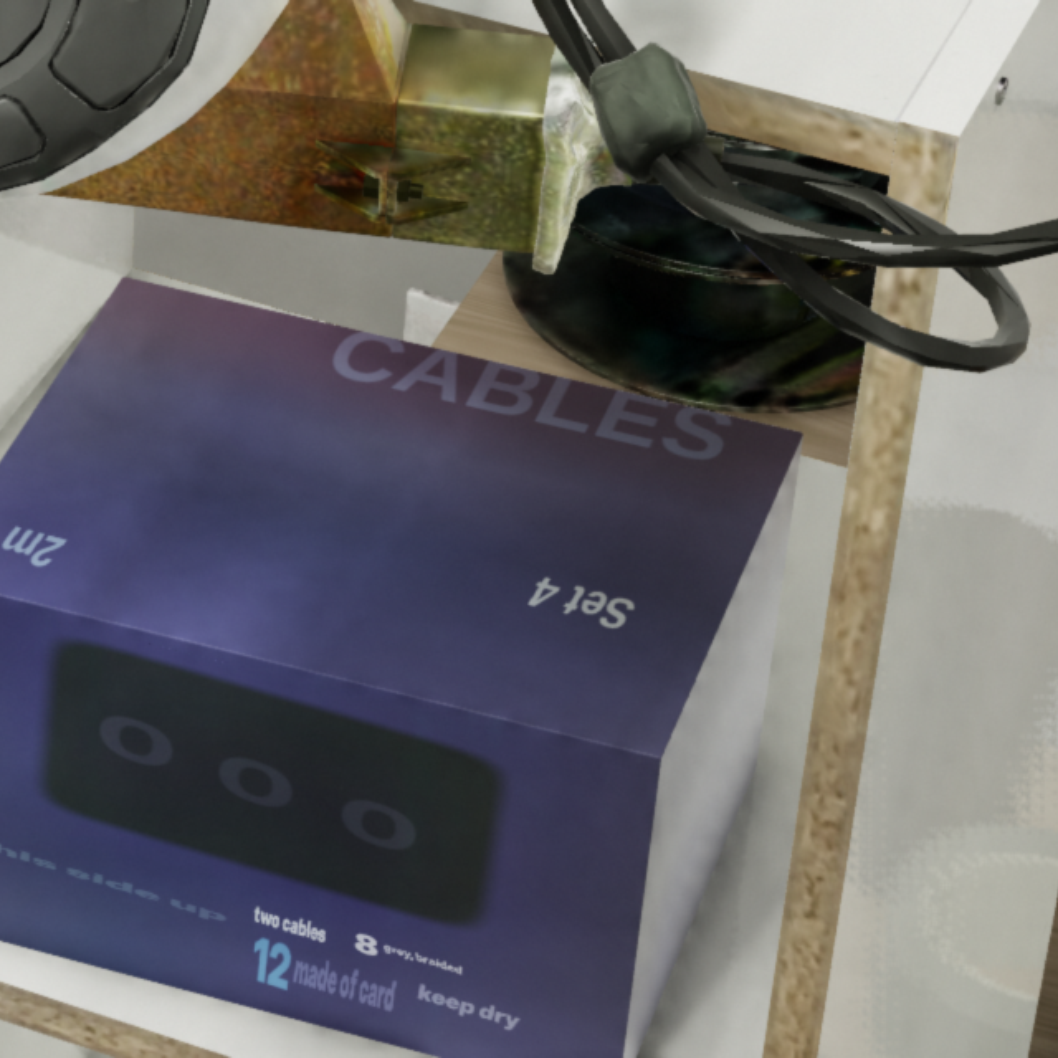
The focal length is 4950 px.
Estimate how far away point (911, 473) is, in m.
1.010
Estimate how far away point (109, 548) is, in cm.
115.7
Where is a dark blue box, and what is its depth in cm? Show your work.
Location: (190, 579)
Edges: (262, 1009), (415, 344)
Size in the image = √((415 - 262)² + (1009 - 344)²) = 682 px
Actual size ≈ 16.9 cm
Depth = focal length · actual size / size in the image = 4950 · 16.9 / 682 = 122.7 cm
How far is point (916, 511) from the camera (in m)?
1.028
